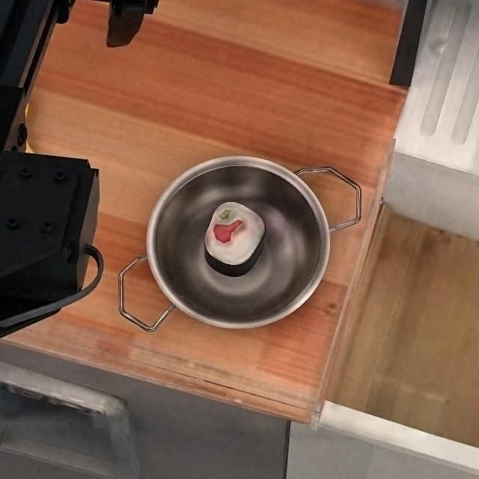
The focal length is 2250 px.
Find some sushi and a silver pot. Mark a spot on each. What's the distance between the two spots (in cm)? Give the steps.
Sushi: at (221, 242), depth ~ 117.5 cm
Silver pot: at (182, 256), depth ~ 119.2 cm
Gap across the image ~ 2.3 cm
Depth gap = 119.2 - 117.5 = 1.7 cm
Straight-line distance = sqrt(gap across the image**2 + depth gap**2) = sqrt(2.3**2 + 1.7**2) = 2.9 cm
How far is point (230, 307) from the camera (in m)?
1.184
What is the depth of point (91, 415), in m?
1.296
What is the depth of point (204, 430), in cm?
126.3
